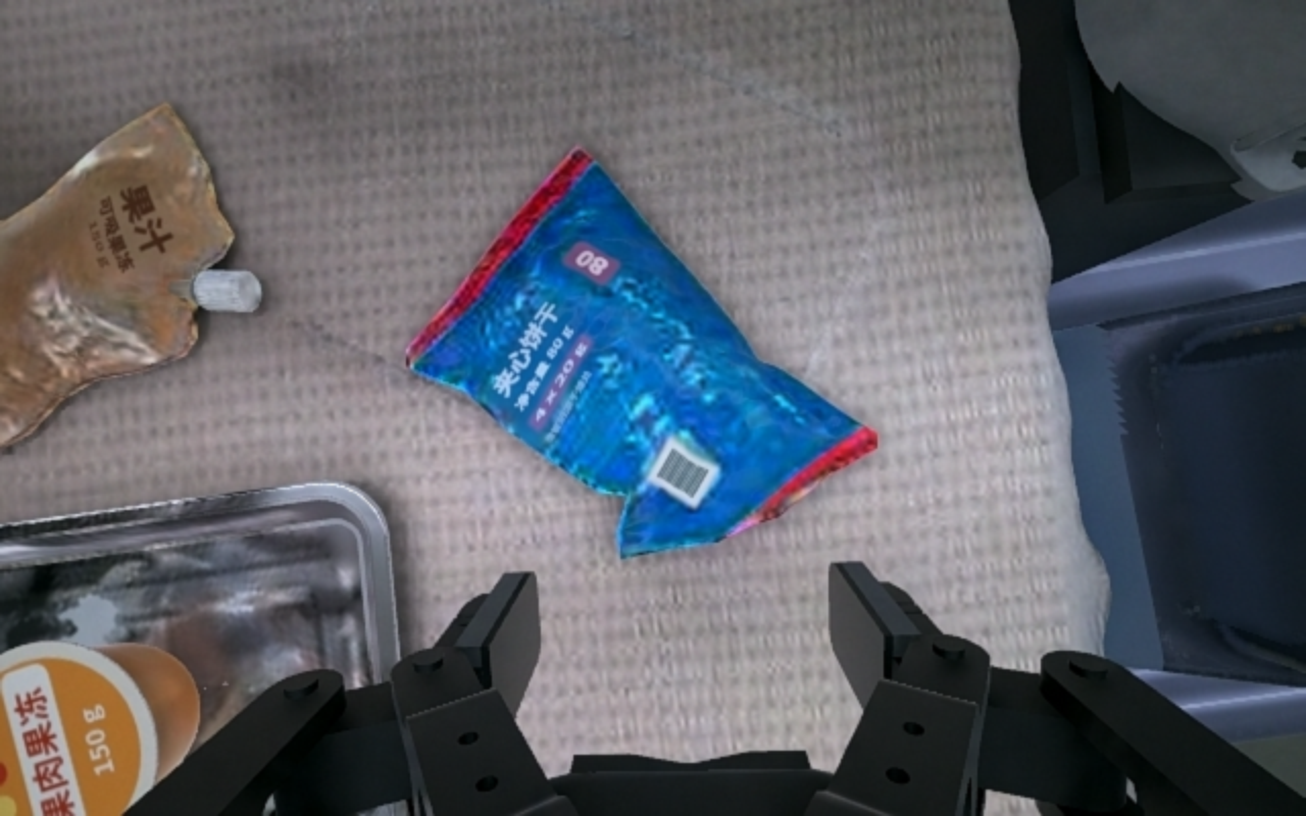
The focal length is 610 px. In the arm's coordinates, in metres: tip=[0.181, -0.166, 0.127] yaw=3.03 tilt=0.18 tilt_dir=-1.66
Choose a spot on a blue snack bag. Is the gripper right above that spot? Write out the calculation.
Blue snack bag: at (649, 409)
Spot straight below the gripper: (681, 528)
Offset right in the image ≈ -0.011 m
Offset up in the image ≈ 0.052 m
Image right, in the arm's axes = (cos(yaw), sin(yaw)) = (cos(3.03), sin(3.03)) = (-0.994, 0.111)
Image up, in the arm's axes = (-sin(yaw), cos(yaw)) = (-0.111, -0.994)
Move = offset right × image right + offset up × image up = -0.011 × (-0.994, 0.111) + 0.052 × (-0.111, -0.994) = (0.005, -0.053) m
Target = tip + move = (0.181, -0.166) + (0.005, -0.053) = (0.186, -0.219) m
Distance to move = √(0.005² + (-0.053)²) = 0.053 m
Lined up (within 0.02 m)? 0.053 ≥ 0.02, so no
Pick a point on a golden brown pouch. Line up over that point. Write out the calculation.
Golden brown pouch: at (131, 196)
Spot straight below the gripper: (681, 528)
Offset right in the image ≈ -0.252 m
Offset up in the image ≈ 0.163 m
Image right, in the arm's axes = (cos(yaw), sin(yaw)) = (cos(3.03), sin(3.03)) = (-0.994, 0.111)
Image up, in the arm's axes = (-sin(yaw), cos(yaw)) = (-0.111, -0.994)
Move = offset right × image right + offset up × image up = -0.252 × (-0.994, 0.111) + 0.163 × (-0.111, -0.994) = (0.232, -0.190) m
Target = tip + move = (0.181, -0.166) + (0.232, -0.190) = (0.413, -0.356) m
Distance to move = √(0.232² + (-0.190)²) = 0.300 m
Already lined up (within 0.02 m)? 0.300 ≥ 0.02, so no
